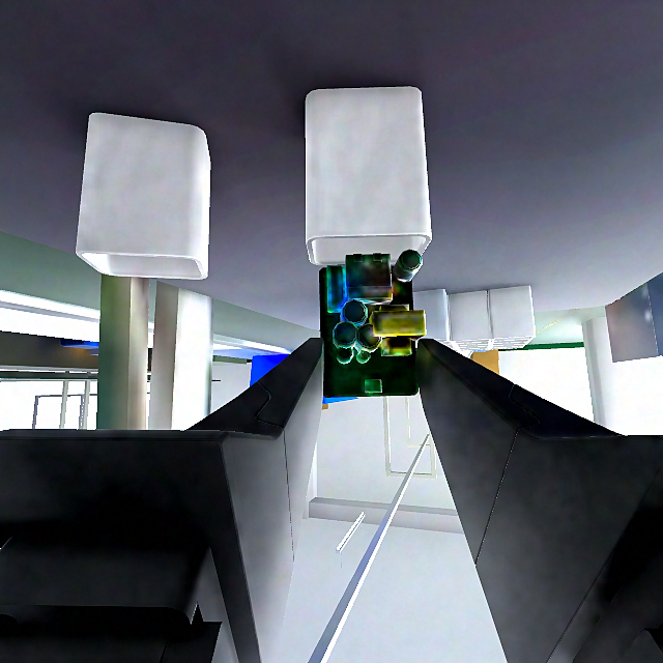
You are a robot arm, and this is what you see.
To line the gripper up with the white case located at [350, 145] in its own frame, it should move 1 cm to the left and 6 cm up.
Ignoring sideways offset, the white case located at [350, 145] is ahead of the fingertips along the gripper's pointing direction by 2 cm.
